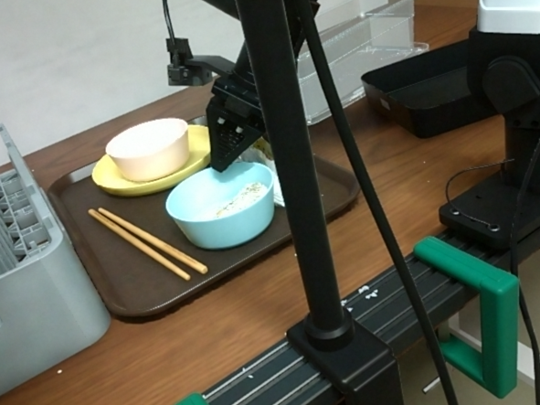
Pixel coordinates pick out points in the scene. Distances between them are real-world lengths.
<question>I'm wondering how far pixel (487,155) is from pixel (389,210).</question>
<answer>14.4 centimeters</answer>
<question>Next: the light blue bowl at pixel (197,203) or pixel (299,133), which is closer to the camera?</question>
<answer>pixel (299,133)</answer>
<question>The pale pink bowl at pixel (161,157) — depth?</question>
<answer>70.2 centimeters</answer>
<question>How much distance separates the camera from pixel (274,394)?</question>
<answer>36.3 centimeters</answer>
<question>How far does pixel (432,245) lie from the point of view of this shot?</question>
<answer>43.4 centimeters</answer>
<question>Need to know if pixel (487,155) is further from the camera than pixel (2,167). Answer yes or no.</question>
<answer>no</answer>
<question>quick q: pixel (389,210) farther from cam than pixel (454,3)? Answer yes or no.</question>
<answer>no</answer>
